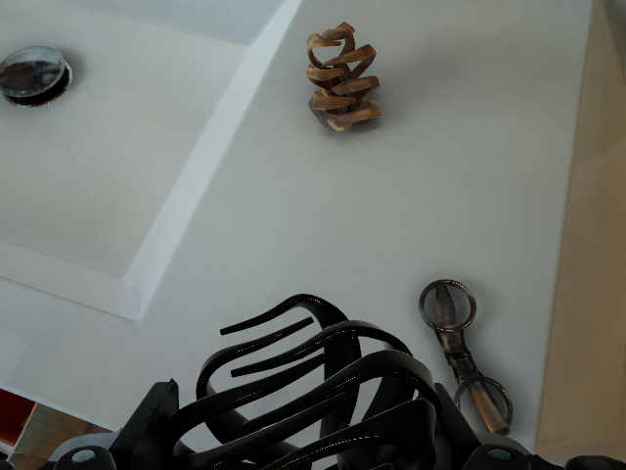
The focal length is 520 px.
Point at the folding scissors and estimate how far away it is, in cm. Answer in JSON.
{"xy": [478, 388], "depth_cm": 23.4}
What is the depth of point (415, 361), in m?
0.140
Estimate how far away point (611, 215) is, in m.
0.362
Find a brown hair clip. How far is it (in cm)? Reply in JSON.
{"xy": [336, 111], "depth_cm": 30.8}
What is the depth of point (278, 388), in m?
0.143
